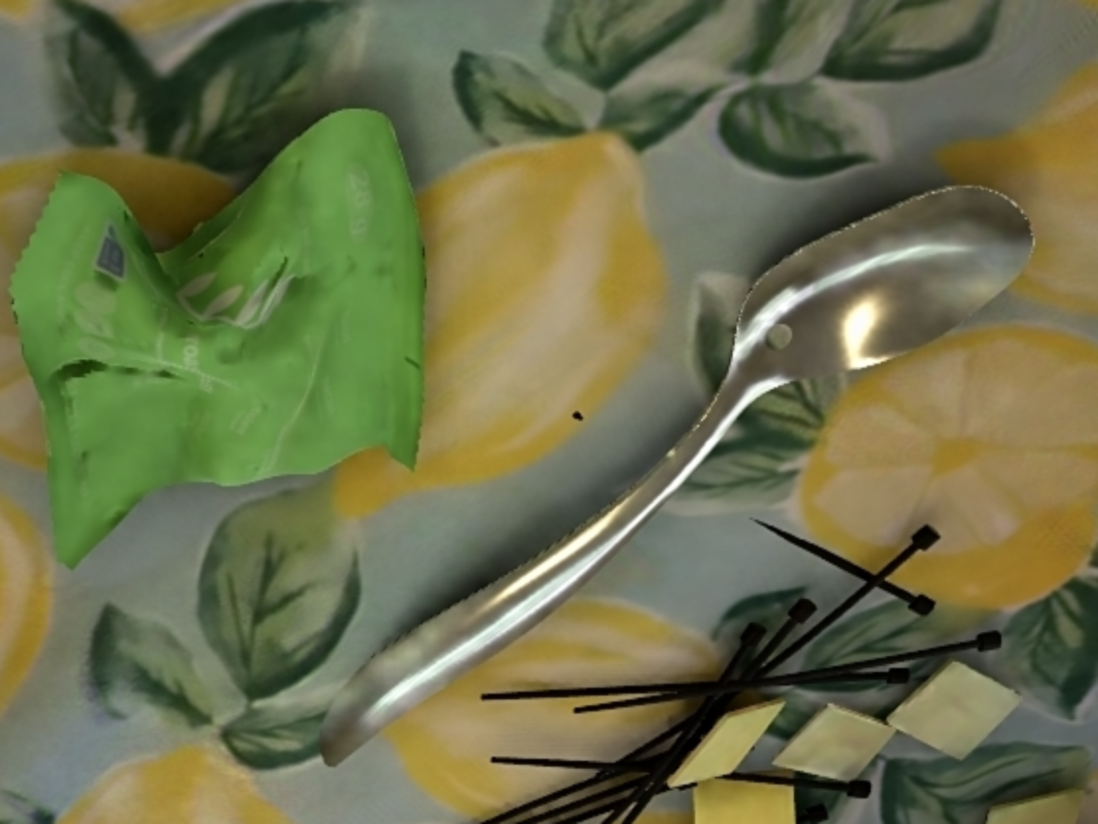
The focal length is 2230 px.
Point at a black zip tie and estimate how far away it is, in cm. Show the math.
Position in the image: (927, 536)
Edge pixels: (779, 665), (934, 529)
Apparent span = √((934 - 779)² + (665 - 529)²) = 206 px
Physical span ≈ 4.7 cm
Distance from the camera = focal length × physical span / apparent span = 2230 × 4.7 / 206 = 50.9 cm
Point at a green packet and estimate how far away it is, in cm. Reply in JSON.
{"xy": [119, 330], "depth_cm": 38.7}
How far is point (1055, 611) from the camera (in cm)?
50.5
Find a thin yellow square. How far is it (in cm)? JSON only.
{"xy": [755, 815], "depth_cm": 53.6}
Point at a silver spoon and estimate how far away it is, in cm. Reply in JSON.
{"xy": [917, 283], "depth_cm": 44.1}
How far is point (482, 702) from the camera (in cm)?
51.3
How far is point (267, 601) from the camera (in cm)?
48.0
